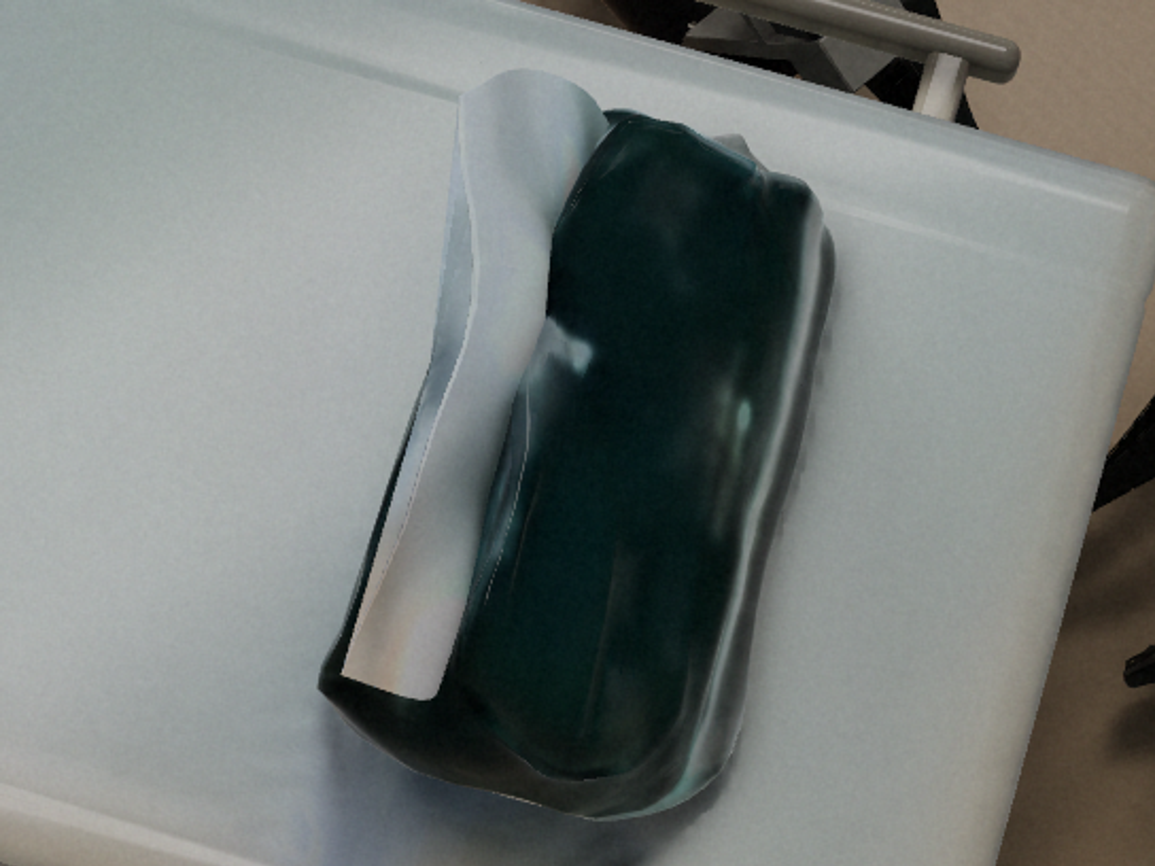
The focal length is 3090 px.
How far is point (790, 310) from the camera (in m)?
0.761
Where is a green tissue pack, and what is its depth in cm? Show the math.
Location: (597, 251)
Opposite edges: (507, 795), (670, 121)
Size in the image = √((670 - 507)² + (795 - 121)²) = 693 px
Physical size ≈ 16.3 cm
Distance = focal length · physical size / size in the image = 3090 · 16.3 / 693 = 72.7 cm
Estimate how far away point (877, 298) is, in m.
0.798
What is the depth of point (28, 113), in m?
0.805
